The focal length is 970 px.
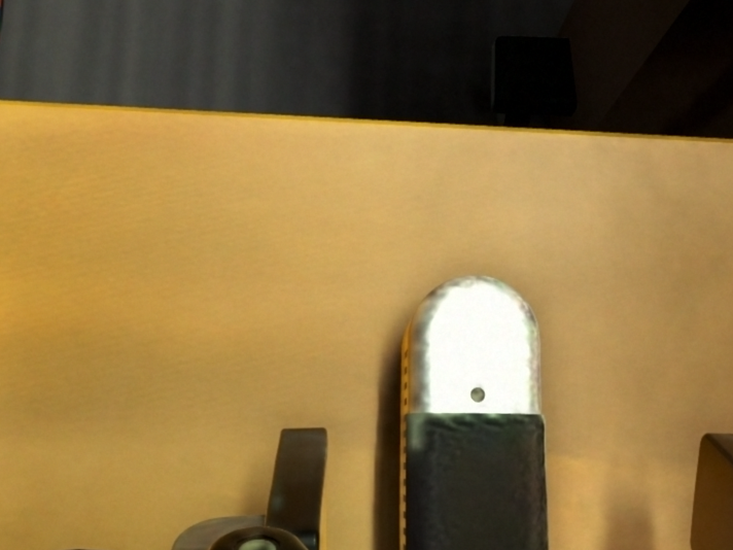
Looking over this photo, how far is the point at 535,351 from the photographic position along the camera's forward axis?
6.63 inches

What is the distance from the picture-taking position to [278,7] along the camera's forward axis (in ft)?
3.34

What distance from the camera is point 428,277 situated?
19.4 cm

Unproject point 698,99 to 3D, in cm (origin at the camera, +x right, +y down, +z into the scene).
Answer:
(26.1, -13.8, 76.8)

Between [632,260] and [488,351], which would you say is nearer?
[488,351]

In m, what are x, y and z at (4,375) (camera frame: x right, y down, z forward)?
(-0.071, 0.020, 0.187)

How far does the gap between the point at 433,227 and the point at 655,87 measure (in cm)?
60.6

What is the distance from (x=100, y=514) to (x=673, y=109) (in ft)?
2.30

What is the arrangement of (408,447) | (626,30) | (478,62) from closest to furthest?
(408,447) < (626,30) < (478,62)

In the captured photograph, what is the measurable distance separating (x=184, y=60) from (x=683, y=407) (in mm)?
886

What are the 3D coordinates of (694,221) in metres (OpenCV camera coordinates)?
(0.066, -0.011, 0.198)

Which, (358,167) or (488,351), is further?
(358,167)

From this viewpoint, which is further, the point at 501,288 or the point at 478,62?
the point at 478,62

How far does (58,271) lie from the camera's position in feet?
0.63

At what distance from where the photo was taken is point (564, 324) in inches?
7.58

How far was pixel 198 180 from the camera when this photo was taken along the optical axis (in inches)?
7.74

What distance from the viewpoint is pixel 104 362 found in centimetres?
18.9

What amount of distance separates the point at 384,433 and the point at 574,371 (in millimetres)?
39

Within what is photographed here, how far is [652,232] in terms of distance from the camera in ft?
0.65

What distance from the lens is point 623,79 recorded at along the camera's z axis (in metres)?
0.76

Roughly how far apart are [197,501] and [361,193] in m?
0.07

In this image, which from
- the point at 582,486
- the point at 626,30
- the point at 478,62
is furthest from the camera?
the point at 478,62
